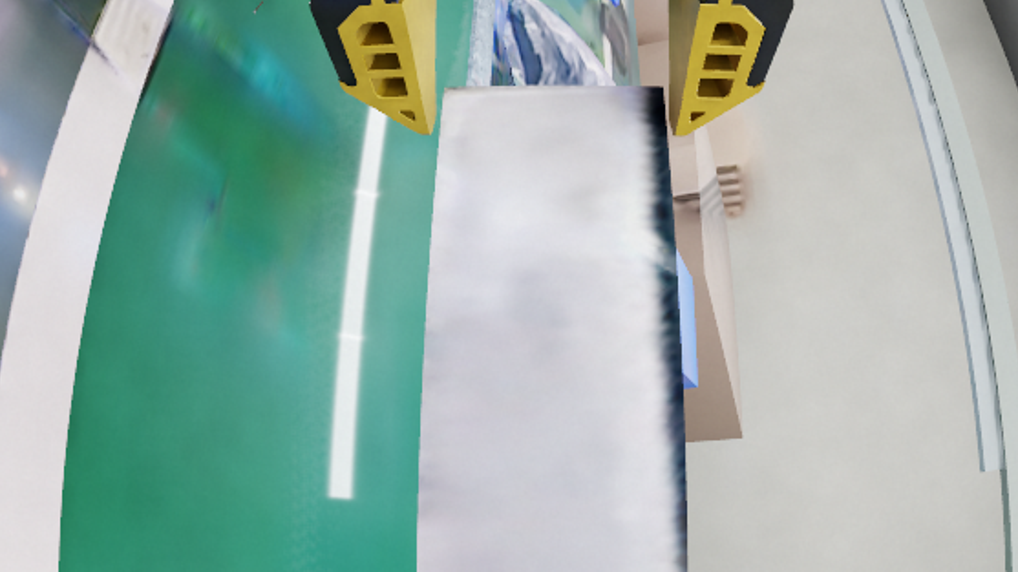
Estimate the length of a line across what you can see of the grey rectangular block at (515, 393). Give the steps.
True size ≈ 7.8 cm
Opposite edges: (422, 393), (683, 393)
Size in the image = 683 - 422 = 261 px
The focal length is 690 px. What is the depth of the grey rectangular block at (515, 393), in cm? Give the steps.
Depth = focal length × true size / size in the image = 690 × 7.8 / 261 = 20.6 cm
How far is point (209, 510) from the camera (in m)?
0.323
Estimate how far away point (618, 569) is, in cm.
18.3
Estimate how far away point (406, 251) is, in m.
0.558
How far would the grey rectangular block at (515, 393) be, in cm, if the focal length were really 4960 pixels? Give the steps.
Depth = focal length × true size / size in the image = 4960 × 7.8 / 261 = 148.2 cm
